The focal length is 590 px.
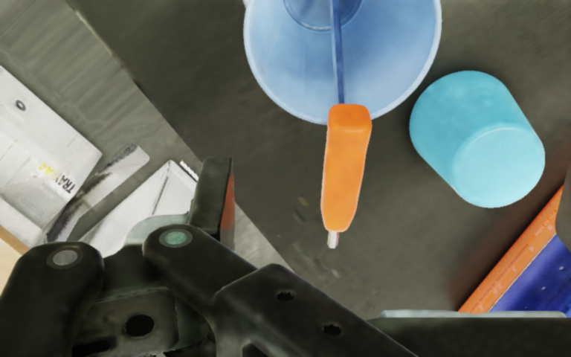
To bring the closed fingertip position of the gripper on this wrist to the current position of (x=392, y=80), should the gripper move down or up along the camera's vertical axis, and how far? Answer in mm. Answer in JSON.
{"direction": "up", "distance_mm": 47}

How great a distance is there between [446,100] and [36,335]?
35.2 centimetres

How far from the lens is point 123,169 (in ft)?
4.888

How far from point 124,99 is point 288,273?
1.416m

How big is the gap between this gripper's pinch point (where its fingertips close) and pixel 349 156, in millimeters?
90

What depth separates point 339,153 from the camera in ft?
0.834

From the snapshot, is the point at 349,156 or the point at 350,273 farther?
the point at 350,273

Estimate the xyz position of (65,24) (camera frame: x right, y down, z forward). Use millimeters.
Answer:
(-505, -353, 1353)

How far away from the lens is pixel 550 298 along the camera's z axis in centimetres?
46.6

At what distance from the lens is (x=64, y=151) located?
1376 mm

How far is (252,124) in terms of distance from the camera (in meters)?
0.433

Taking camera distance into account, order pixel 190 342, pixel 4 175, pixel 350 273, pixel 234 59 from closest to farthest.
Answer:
1. pixel 190 342
2. pixel 234 59
3. pixel 350 273
4. pixel 4 175

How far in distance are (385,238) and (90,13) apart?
278 millimetres

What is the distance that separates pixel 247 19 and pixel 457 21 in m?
0.195

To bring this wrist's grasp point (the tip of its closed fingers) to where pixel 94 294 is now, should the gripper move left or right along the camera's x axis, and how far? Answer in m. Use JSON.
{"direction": "left", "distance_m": 0.061}

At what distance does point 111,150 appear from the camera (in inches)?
58.81

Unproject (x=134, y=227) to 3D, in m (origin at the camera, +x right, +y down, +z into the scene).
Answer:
(-0.031, 0.010, 0.120)

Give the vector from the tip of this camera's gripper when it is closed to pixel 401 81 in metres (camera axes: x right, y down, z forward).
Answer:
(0.028, -0.046, 0.128)

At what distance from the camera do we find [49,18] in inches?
53.05

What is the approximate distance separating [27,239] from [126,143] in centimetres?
35.3

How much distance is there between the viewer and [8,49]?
1376 mm

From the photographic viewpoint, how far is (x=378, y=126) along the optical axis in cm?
43.6

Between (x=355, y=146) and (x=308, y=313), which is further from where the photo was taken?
(x=355, y=146)

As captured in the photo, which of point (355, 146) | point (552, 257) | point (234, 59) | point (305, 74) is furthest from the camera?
point (552, 257)

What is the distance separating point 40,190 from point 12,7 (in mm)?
423

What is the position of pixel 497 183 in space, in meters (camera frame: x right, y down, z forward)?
(0.132, 0.003, 0.367)

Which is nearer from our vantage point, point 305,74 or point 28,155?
point 305,74
